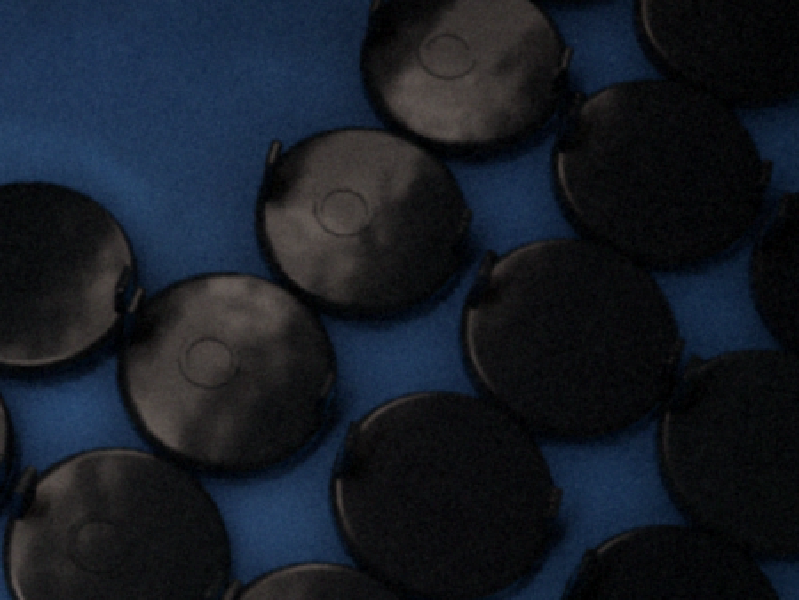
To fit around the black disc at (242, 400), the fingers should spread 2.2cm.
